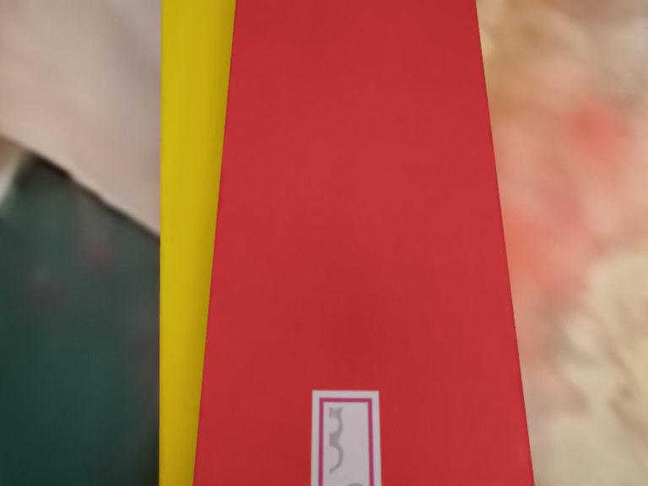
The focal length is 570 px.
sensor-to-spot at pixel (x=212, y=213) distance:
16 cm.
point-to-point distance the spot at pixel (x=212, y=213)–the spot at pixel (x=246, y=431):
6 cm.
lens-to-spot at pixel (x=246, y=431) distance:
13 cm.
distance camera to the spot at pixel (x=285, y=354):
14 cm.
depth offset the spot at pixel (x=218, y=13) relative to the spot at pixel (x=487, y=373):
5 cm.
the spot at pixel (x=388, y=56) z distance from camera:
17 cm.
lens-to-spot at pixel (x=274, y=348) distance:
14 cm.
